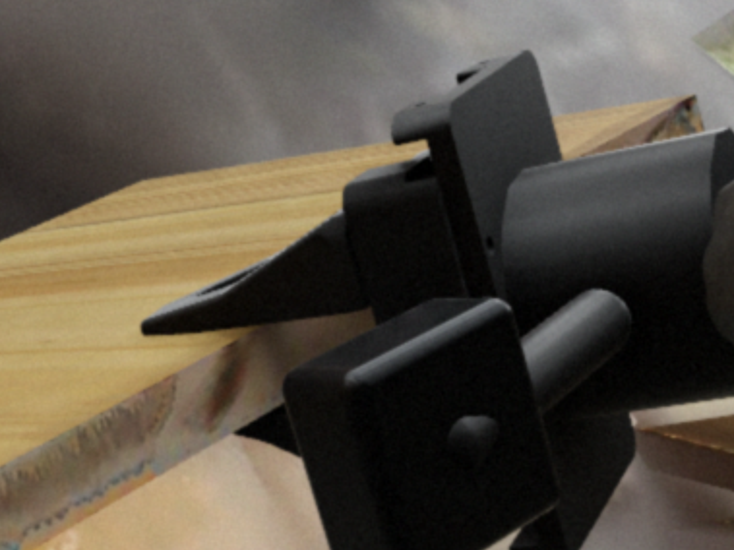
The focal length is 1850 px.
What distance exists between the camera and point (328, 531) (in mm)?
331

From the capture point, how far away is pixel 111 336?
45.7cm

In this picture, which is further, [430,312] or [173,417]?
[173,417]

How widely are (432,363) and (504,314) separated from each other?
19 millimetres

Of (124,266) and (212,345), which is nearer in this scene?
(212,345)

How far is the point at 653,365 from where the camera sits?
382mm

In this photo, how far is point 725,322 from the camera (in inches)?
14.55

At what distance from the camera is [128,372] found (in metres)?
0.41

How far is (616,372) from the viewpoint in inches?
15.18

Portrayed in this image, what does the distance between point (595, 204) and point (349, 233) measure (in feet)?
0.17

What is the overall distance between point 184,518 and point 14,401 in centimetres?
33.6

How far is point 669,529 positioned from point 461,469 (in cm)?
63.9

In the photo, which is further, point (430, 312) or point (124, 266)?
point (124, 266)

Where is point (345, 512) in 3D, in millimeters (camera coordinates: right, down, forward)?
(-4, 42, 325)

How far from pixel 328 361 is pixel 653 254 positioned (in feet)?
0.28

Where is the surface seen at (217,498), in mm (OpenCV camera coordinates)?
(-62, 92, 761)

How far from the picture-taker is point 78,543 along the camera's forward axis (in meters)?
0.71

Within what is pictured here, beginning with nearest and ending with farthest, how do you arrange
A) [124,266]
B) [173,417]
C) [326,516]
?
1. [326,516]
2. [173,417]
3. [124,266]

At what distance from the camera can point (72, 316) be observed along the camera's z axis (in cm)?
49.6

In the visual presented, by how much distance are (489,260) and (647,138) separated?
16.9 centimetres

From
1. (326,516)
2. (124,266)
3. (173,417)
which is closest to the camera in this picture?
(326,516)

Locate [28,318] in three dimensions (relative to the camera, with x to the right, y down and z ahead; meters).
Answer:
(-0.094, 0.012, 0.512)

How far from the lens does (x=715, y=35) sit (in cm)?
122.2
